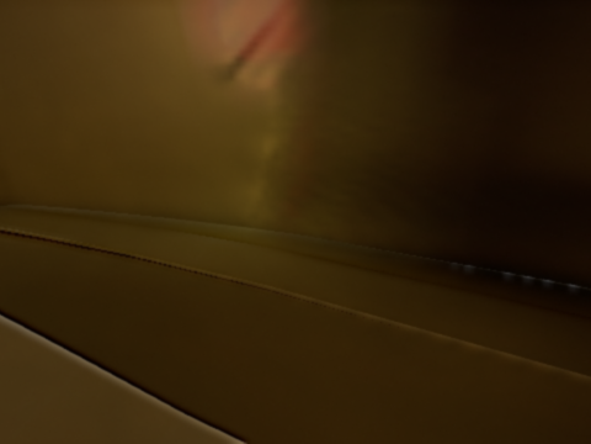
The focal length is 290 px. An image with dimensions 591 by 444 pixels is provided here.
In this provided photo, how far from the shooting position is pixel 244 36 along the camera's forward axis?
0.286 feet

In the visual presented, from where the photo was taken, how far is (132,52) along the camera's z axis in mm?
103

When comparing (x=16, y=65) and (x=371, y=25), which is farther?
(x=16, y=65)

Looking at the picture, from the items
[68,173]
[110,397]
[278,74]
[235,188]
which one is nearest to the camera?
[110,397]

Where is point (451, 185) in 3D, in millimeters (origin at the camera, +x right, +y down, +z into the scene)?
(44, -11, 83)

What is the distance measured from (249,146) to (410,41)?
2.26 inches

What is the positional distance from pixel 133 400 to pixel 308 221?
7.1 centimetres

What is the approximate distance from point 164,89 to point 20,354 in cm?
9.5

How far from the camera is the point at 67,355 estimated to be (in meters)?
0.079

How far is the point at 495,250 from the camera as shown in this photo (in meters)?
0.085

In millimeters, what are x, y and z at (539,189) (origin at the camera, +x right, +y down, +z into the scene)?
(63, -9, 76)

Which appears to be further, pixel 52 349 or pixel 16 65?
pixel 16 65

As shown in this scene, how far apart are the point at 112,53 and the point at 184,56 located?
0.032m

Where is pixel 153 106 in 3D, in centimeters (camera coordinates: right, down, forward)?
(-5.5, -4.5, 11.1)

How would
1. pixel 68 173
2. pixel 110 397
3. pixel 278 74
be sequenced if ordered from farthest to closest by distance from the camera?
1. pixel 68 173
2. pixel 278 74
3. pixel 110 397

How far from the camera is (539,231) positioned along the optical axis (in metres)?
0.079

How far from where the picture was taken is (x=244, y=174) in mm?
109

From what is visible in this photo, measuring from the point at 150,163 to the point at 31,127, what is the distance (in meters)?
0.074

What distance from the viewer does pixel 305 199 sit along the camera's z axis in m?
0.103

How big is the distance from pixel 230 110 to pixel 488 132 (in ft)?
0.255

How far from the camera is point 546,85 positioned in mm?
67

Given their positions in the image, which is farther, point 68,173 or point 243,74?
point 68,173

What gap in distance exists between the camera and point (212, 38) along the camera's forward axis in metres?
0.091
